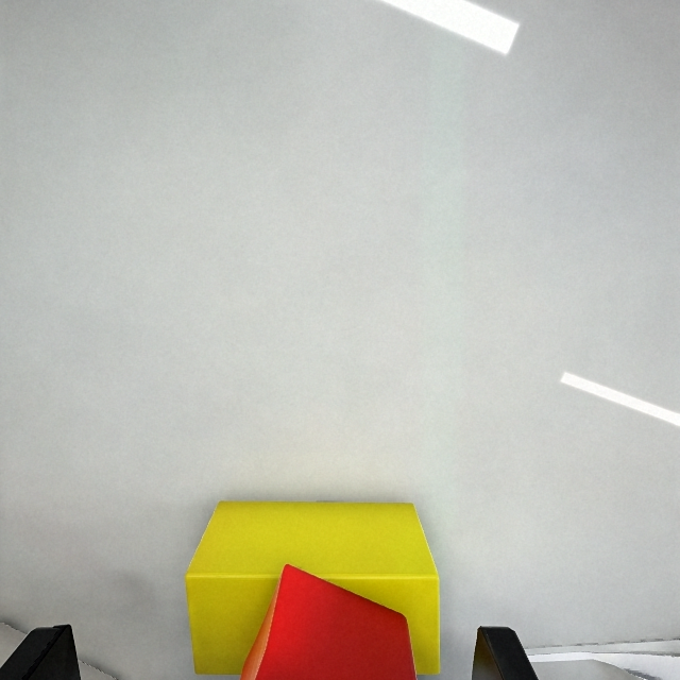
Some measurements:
- How far off is the yellow block at column 351, row 560 from whoever took this picture? Reply in plain English.
- Relative to the camera, the yellow block at column 351, row 560 sits at a depth of 9.5 cm.
- Quick one: depth of the surface at column 517, row 386? Reply in plain English.
- The surface at column 517, row 386 appears at a camera distance of 11.2 cm.
- depth of the surface at column 184, row 322
Reply in plain English.
- Looking through the camera, the surface at column 184, row 322 is about 10.7 cm away.
